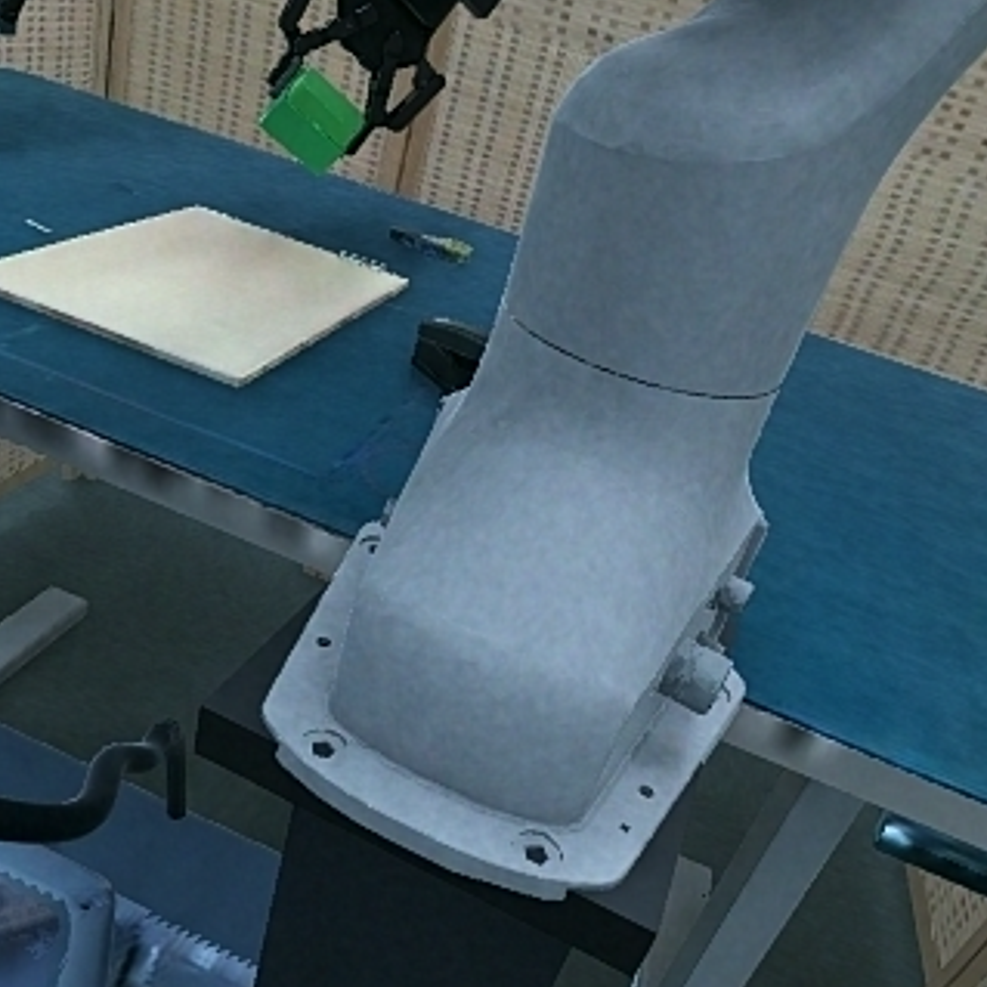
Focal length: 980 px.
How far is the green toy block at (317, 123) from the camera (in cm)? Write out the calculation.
Physical span ≈ 6.5 cm
Endpoints: (282, 92), (346, 150)
Span in pixels = √((346 − 282)² + (150 − 92)²) = 86 px
Distance = focal length × physical span ÷ span in pixels = 980 × 6.5 ÷ 86 = 74.1 cm
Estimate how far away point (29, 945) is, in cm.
43.7
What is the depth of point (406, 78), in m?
1.33
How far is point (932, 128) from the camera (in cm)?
117.7
